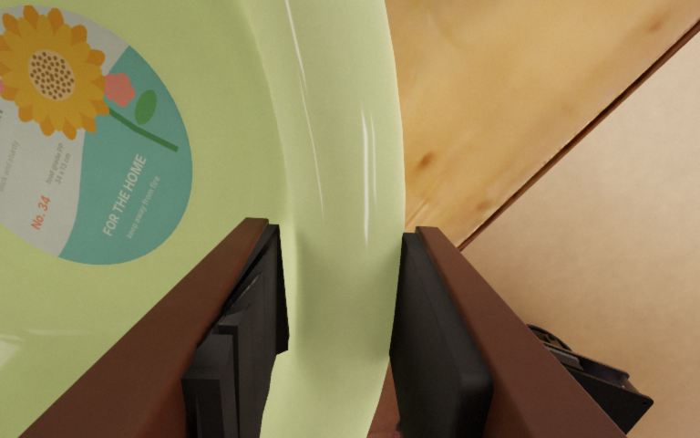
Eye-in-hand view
Input: Is the surface at x=429, y=436 or the surface at x=34, y=49 the nearer one? Answer in JSON.
Output: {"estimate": "surface at x=429, y=436"}
Input: What's the depth of the surface at x=85, y=299 in this frame in centimeters? Answer in JSON.
Output: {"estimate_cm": 22.4}
Input: Depth of the surface at x=324, y=89 from the viewer in centimeters? Answer in JSON.
Output: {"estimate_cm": 4.8}
Input: dist the surface at x=324, y=89 to the surface at x=152, y=28 in centimeters? Answer in JSON.
Output: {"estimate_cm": 17.0}
Input: What's the depth of the surface at x=152, y=28 in this frame in centimeters? Answer in JSON.
Output: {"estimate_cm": 16.9}
Input: Need the closer of the surface at x=393, y=370 and the surface at x=136, y=70 to the camera. Answer in JSON.
Output: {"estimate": "surface at x=393, y=370"}
